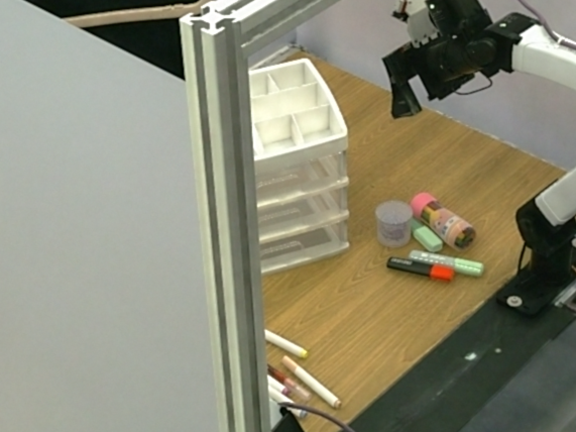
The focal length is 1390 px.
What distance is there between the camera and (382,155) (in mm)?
2424

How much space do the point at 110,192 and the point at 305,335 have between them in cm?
101.8

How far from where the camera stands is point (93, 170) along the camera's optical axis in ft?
3.59

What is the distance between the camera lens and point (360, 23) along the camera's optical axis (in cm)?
261.7

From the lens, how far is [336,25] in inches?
104.95

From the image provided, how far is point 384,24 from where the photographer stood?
101.33 inches

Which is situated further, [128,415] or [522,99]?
[522,99]

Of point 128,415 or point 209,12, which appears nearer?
point 209,12

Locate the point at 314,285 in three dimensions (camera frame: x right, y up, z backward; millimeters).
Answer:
(41, -108, -2165)

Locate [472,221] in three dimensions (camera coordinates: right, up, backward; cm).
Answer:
(30.4, -0.9, -227.4)

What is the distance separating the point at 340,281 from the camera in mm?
2170

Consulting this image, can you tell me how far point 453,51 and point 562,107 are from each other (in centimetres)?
42.6

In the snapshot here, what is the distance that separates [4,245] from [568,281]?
1097mm

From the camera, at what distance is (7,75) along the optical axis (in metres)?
1.11

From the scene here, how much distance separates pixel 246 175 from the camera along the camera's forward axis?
0.93m

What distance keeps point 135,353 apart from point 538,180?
1294 millimetres

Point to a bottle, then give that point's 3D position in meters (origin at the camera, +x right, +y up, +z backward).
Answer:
[453, 230], at (0.263, -0.023, -2.194)

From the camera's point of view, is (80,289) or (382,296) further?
(382,296)
